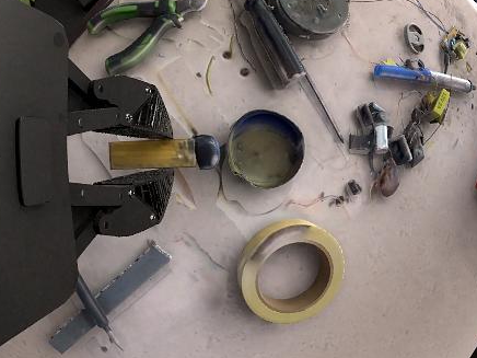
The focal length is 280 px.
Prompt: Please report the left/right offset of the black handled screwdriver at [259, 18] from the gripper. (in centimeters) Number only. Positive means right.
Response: 6.1

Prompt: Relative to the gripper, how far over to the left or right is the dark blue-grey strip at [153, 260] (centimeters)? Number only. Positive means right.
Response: -2.4

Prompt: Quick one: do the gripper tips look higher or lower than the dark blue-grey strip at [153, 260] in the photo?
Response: higher

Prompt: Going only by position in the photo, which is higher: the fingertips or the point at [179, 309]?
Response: the fingertips

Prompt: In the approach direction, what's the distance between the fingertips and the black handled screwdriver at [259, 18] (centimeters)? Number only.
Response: 3.6

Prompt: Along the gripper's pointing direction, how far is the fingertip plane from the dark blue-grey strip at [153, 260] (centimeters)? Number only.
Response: 1.0

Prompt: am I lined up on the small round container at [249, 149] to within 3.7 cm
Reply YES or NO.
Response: NO

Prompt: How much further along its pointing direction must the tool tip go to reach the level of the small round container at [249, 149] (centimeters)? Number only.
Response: 4.6

